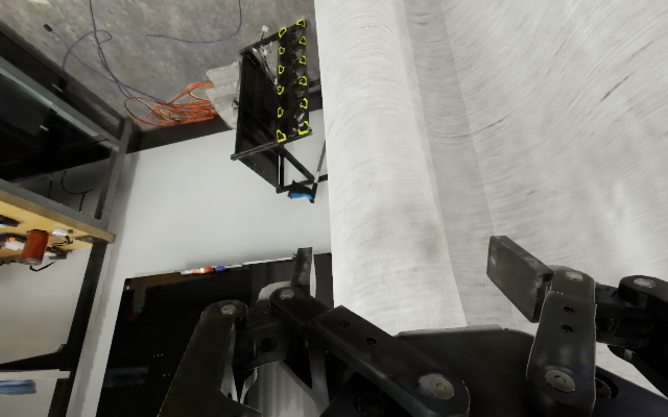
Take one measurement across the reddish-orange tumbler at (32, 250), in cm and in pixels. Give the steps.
Real size ≈ 16.5 cm
Edges: (28, 264), (40, 230)
Apparent size = √((40 − 28)² + (264 − 230)²) = 36 px
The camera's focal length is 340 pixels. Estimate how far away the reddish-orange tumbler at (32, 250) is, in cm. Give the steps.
Distance = focal length × real size / apparent size = 340 × 16.5 / 36 = 155.8 cm
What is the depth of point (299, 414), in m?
1.194
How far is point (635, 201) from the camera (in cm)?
18.0
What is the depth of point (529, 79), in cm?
26.5
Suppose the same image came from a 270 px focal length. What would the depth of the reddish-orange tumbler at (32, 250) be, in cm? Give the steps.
Distance = focal length × real size / apparent size = 270 × 16.5 / 36 = 123.8 cm
